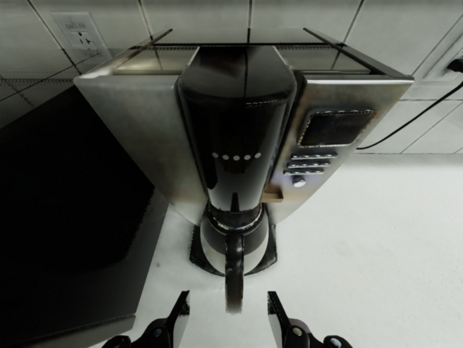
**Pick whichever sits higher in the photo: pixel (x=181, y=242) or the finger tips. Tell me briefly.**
In the photo, pixel (x=181, y=242) appears higher than the finger tips.

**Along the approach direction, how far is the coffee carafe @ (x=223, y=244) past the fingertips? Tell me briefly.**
73 millimeters along the approach axis.

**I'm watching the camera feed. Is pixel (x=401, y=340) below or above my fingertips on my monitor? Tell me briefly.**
In the picture, pixel (x=401, y=340) is below the fingertips.

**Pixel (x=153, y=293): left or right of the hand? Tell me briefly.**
Left, that's it.

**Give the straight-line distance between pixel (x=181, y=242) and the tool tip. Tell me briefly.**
273 millimeters away.

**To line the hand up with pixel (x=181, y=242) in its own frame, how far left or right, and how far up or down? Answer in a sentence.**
Move 124 millimeters left and 28 millimeters down.

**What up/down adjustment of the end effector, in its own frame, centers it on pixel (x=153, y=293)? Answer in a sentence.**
Shift 114 millimeters down.

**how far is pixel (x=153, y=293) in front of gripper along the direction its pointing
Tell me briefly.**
Approximately 191 millimeters.

